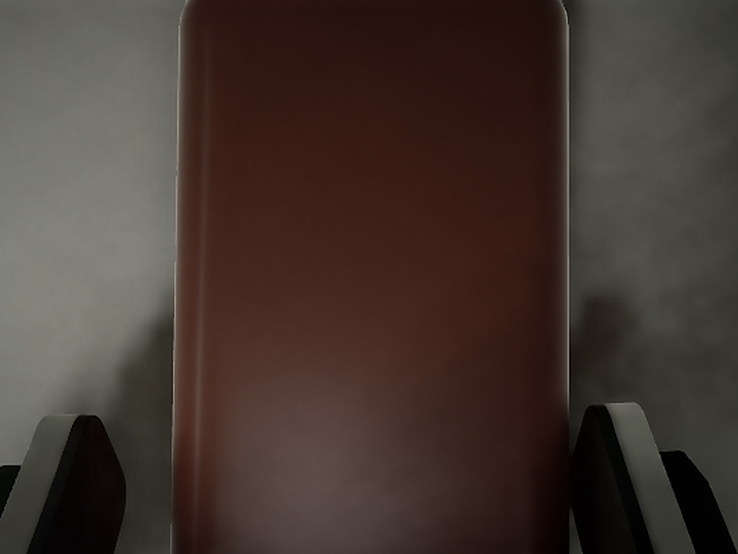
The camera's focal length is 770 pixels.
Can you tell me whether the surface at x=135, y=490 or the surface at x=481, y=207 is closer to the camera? surface at x=481, y=207
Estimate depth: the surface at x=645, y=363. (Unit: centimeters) 13.5
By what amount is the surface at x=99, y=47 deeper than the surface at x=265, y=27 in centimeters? 3.8
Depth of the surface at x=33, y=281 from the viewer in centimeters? 13.9
